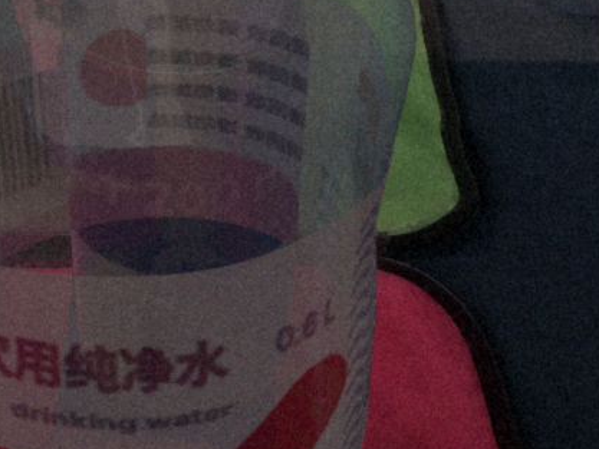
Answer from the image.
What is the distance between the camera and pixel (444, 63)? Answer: roughly 53.2 centimetres
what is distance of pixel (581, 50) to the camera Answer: roughly 54.9 centimetres
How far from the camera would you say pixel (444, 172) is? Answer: roughly 47.5 centimetres
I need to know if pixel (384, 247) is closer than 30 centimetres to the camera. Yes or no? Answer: no
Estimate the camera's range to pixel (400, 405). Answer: roughly 38.5 centimetres
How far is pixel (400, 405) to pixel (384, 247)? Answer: roughly 7.2 centimetres
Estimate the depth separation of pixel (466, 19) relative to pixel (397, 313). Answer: roughly 15.0 centimetres
